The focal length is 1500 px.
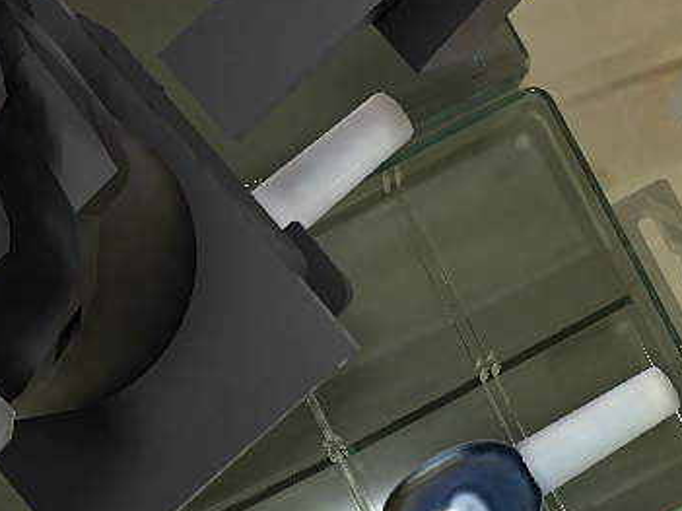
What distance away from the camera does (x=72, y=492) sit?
28.0 centimetres

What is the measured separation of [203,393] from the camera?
0.276 m

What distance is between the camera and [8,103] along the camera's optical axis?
209mm

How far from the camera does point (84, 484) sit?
0.279 meters

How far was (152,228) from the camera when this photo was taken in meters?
0.252

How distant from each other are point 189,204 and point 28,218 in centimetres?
6.6

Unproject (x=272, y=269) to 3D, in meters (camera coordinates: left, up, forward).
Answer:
(0.012, -0.002, 0.274)

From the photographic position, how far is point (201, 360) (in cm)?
27.6

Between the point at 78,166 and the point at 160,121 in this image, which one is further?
the point at 160,121

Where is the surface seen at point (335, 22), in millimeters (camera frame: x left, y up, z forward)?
(1, 40, 258)

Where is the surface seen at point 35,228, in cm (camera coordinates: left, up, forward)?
(4.3, 0.4, 21.3)

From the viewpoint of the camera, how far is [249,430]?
0.274m

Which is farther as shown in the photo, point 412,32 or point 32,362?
point 412,32

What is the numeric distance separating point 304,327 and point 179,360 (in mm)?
24

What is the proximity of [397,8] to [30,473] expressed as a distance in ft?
0.356

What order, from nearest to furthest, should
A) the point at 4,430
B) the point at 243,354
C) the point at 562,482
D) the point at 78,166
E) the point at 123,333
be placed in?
the point at 4,430 → the point at 78,166 → the point at 123,333 → the point at 243,354 → the point at 562,482

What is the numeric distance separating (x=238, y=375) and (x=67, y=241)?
2.73 inches

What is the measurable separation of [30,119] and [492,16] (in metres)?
0.097

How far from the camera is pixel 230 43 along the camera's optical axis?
26.2 cm

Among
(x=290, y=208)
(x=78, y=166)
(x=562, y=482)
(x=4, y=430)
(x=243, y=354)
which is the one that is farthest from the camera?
(x=562, y=482)

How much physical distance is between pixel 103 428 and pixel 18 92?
8.9 centimetres

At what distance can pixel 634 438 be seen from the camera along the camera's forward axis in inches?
16.76

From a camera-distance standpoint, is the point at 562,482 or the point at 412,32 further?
the point at 562,482
